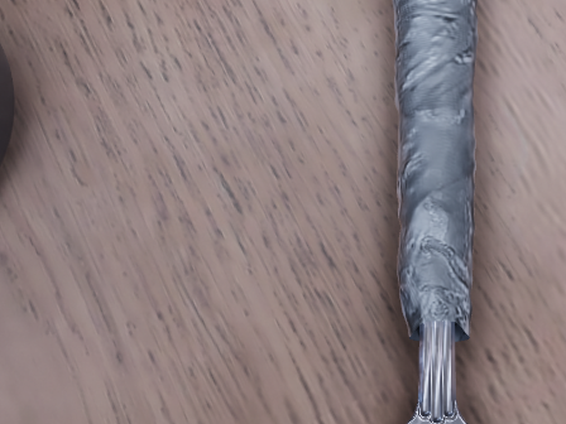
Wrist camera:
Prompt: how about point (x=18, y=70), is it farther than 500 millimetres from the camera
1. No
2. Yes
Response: 1

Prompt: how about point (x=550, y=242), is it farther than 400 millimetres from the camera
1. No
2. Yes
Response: 1

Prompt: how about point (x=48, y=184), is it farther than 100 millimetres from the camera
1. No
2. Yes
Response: 2

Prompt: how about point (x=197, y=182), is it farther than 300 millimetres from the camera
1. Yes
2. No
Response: 2

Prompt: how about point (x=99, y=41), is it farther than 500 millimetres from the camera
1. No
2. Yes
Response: 1

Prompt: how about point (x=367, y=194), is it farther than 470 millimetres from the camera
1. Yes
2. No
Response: 2

